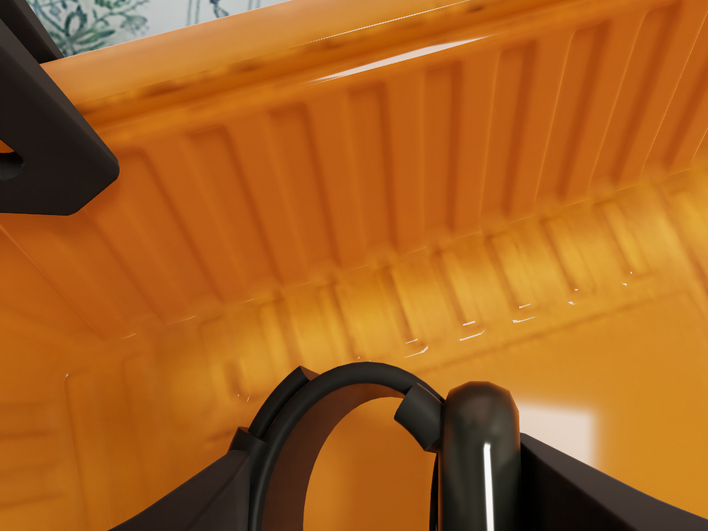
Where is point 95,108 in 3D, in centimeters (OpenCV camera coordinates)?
(-4.3, -2.6, 10.4)

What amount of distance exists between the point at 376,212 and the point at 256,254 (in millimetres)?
30

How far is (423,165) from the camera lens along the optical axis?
13.8 cm

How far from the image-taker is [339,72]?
0.368 ft

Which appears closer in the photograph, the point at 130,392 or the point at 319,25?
the point at 319,25

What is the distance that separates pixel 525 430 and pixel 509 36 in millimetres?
88

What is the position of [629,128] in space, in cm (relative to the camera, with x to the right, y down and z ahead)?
(6.7, -3.3, 14.9)

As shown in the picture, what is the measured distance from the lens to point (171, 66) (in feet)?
0.346

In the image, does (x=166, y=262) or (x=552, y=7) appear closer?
(x=552, y=7)

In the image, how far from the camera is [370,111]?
123mm

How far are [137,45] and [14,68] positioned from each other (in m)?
0.027

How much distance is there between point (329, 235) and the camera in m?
0.149

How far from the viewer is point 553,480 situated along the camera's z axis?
74 mm

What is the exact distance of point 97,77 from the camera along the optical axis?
0.105 m

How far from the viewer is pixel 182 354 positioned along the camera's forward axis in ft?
0.503

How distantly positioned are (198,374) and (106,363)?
23 millimetres

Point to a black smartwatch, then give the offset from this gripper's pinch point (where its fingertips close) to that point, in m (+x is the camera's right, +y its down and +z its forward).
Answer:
(462, 489), offset (0.010, -0.005, -0.020)

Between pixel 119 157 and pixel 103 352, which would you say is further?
pixel 103 352
